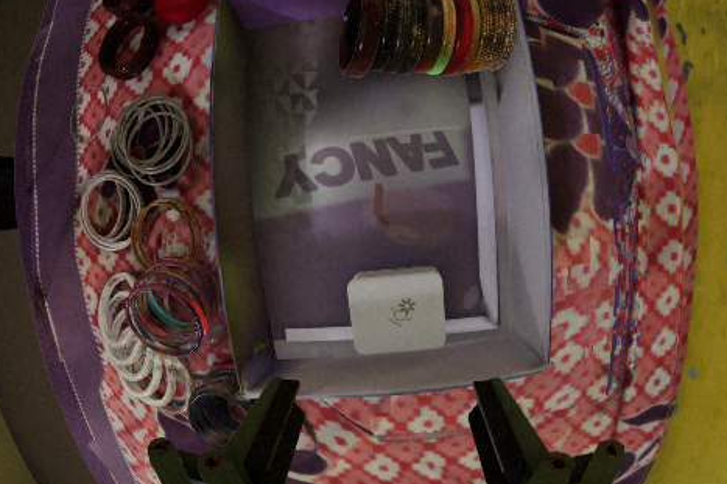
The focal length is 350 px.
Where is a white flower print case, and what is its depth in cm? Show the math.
Pixel: (402, 326)
Edges: (350, 314), (443, 305)
Apparent size = sqrt((443 - 350)**2 + (314 - 305)**2) = 93 px
Physical size ~ 6.3 cm
Depth = focal length * physical size / apparent size = 350 * 6.3 / 93 = 23.7 cm
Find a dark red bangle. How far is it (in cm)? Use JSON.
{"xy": [347, 50], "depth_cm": 24.3}
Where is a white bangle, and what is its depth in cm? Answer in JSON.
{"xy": [106, 293], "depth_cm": 25.7}
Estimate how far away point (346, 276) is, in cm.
26.3
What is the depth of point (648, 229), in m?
0.26
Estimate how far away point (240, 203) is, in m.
0.23
